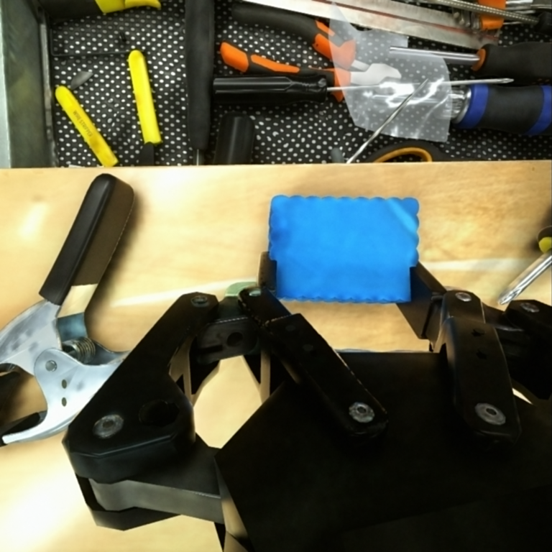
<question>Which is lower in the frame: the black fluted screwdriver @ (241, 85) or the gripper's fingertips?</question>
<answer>The gripper's fingertips.</answer>
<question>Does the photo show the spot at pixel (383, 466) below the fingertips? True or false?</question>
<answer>True.</answer>
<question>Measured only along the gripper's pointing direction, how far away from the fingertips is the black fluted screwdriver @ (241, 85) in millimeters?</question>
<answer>162 millimetres.</answer>
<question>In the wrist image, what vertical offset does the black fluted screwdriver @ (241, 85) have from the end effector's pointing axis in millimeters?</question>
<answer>88 millimetres up.</answer>
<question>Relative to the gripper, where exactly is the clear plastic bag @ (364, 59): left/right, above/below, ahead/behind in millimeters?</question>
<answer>46 millimetres to the right, 107 millimetres up and 171 millimetres forward.</answer>
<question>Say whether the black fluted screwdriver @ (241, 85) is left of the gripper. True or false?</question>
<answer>True.</answer>
